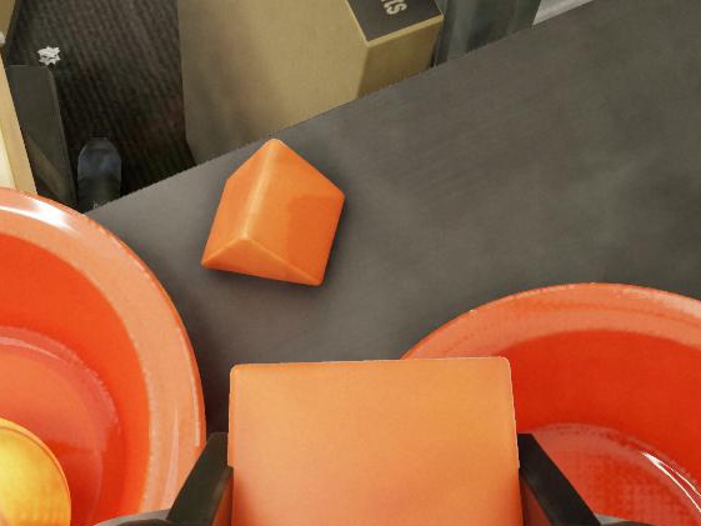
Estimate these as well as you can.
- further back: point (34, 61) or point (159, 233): Point (34, 61)
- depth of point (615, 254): 27.8 centimeters
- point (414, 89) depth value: 30.4 centimeters
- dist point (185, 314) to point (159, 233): 3.5 centimeters
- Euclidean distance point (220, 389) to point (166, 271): 5.1 centimeters
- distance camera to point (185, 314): 27.0 centimeters
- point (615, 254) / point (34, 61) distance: 113.4 centimeters
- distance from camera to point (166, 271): 27.6 centimeters
